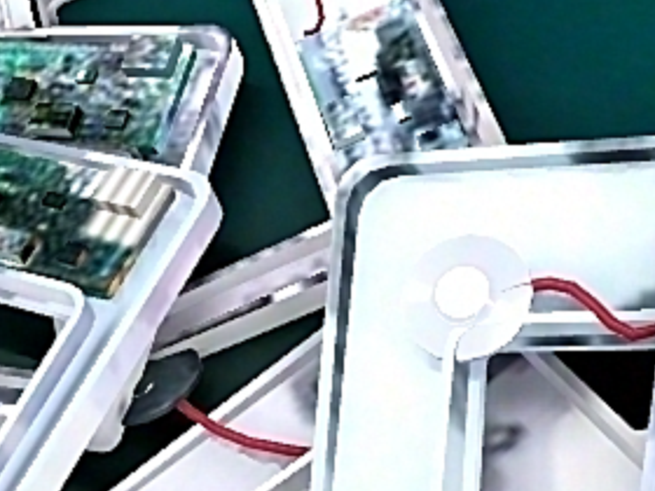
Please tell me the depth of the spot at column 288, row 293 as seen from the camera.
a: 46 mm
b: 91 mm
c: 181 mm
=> c
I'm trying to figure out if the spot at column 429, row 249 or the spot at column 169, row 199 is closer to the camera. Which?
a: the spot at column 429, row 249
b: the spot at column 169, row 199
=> a
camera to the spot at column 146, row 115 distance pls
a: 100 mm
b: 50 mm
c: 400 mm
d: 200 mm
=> d
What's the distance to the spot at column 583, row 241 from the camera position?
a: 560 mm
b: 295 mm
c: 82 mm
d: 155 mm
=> d
